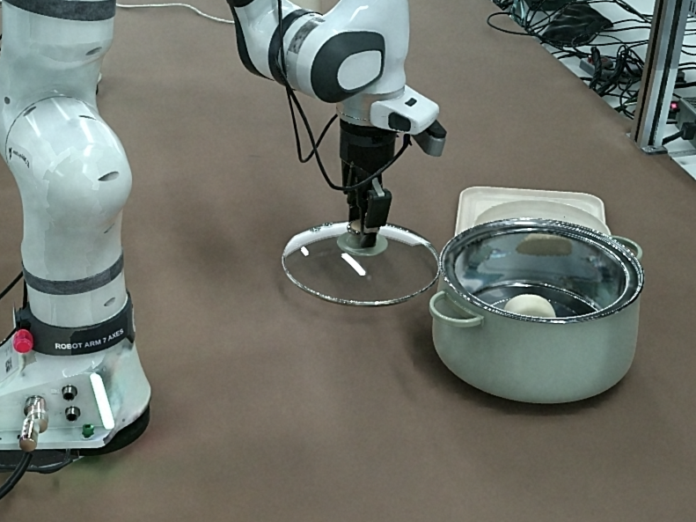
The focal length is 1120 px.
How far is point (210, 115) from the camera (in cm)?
212.8
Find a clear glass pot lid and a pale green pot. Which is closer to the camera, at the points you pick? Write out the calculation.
Clear glass pot lid: at (323, 246), depth ≈ 158.7 cm
Pale green pot: at (560, 362), depth ≈ 129.5 cm
Compare the depths: 129.5 < 158.7
Closer to the camera: pale green pot
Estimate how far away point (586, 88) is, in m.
2.167
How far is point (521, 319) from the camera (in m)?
1.276
